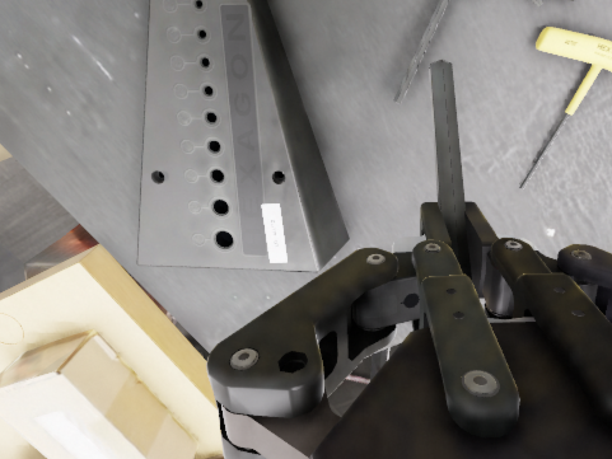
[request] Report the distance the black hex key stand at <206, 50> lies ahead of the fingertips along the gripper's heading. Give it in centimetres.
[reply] 10.8
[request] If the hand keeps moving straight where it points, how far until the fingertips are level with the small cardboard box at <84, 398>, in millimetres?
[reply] 94
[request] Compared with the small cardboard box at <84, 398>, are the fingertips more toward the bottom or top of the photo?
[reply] top
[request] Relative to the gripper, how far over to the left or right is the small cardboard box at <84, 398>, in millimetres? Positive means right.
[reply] -252
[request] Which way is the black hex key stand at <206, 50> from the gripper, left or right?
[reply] left
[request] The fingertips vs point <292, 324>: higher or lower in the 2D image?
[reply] higher
